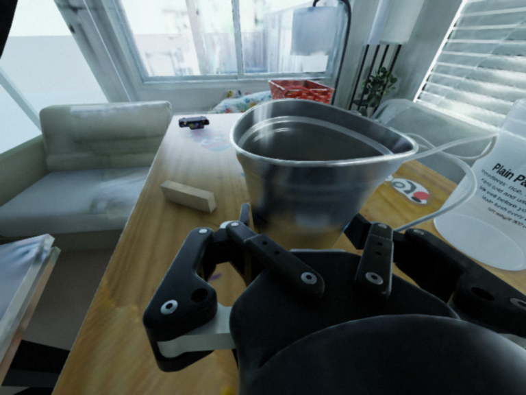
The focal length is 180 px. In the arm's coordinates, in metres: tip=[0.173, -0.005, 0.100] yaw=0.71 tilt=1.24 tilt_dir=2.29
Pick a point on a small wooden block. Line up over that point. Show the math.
Small wooden block: at (201, 200)
Going straight down, the gripper lands at: (289, 224)
Gap right in the picture: about -0.104 m
Gap up in the picture: about 0.049 m
Picture right, in the arm's axes = (cos(yaw), sin(yaw)) = (cos(0.71), sin(0.71)) = (0.758, 0.652)
Picture up, in the arm's axes = (-sin(yaw), cos(yaw)) = (-0.652, 0.758)
Move = gap right * picture right + gap up * picture up = -0.104 * (0.758, 0.652) + 0.049 * (-0.652, 0.758) = (-0.111, -0.031) m
Goal = tip + move = (0.173, -0.005) + (-0.111, -0.031) = (0.062, -0.036) m
Distance to move = sqrt((-0.111)^2 + (-0.031)^2) = 0.115 m
Lined up to begin with (within 0.02 m)? 0.115 >= 0.02, so no
